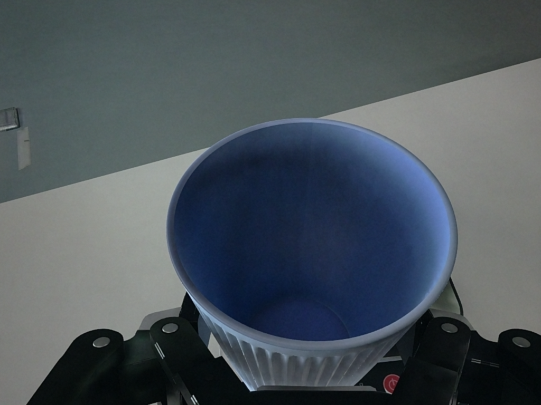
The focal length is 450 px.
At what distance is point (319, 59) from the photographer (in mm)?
1794

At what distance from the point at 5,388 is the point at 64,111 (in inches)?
59.08

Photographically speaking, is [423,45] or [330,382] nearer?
[330,382]

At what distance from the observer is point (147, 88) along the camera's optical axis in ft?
5.492

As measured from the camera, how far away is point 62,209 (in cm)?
35.5

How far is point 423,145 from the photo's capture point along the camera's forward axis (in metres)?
0.402

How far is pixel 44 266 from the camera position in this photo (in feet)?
1.056

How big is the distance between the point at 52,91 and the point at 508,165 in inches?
65.57

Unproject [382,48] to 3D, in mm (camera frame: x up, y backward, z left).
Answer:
(628, -1848, -457)

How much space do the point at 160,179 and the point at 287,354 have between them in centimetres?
28.8

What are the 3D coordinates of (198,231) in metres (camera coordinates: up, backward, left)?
(-0.010, -0.151, 0.024)

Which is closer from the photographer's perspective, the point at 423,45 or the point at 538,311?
the point at 538,311

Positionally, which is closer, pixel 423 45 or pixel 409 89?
pixel 409 89

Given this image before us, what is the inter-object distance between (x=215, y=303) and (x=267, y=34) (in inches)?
74.85

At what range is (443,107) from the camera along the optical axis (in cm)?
43.5

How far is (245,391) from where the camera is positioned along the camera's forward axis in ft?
0.347

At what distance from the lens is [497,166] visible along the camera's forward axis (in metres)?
0.385
